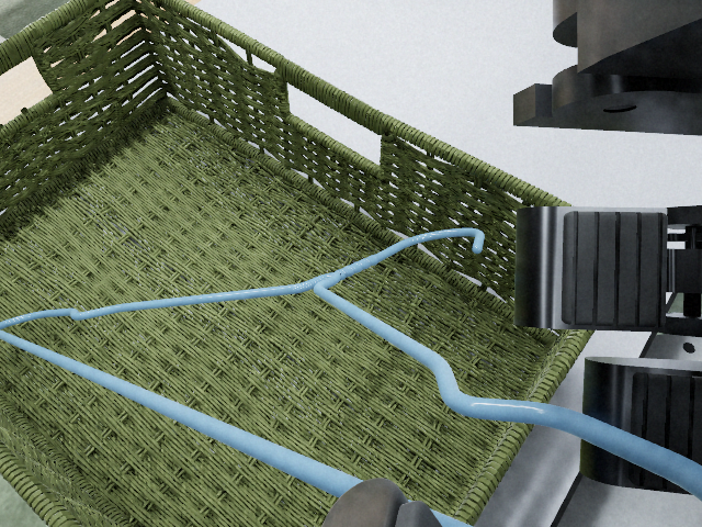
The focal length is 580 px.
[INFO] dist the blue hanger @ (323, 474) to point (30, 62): 23.3 inches
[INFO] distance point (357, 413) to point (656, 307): 10.4 inches
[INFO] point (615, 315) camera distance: 4.2 inches
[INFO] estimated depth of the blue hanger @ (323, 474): 4.4 inches
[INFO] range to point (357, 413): 13.8 inches
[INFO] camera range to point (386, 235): 16.5 inches
